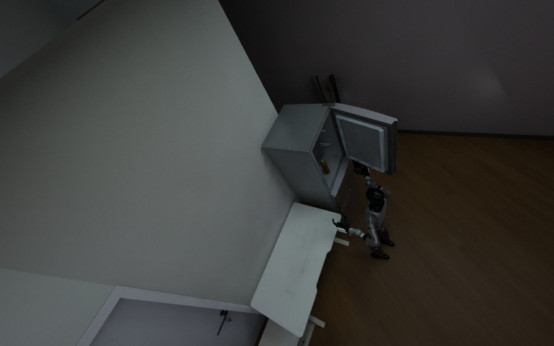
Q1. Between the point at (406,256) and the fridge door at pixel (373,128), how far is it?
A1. 176 centimeters

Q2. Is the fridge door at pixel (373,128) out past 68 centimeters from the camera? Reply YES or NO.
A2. YES

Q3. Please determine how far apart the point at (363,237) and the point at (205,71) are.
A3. 178 centimeters

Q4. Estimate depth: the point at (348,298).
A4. 254 centimeters

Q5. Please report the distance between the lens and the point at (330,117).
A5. 196 centimeters

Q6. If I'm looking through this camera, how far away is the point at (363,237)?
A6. 188 centimeters

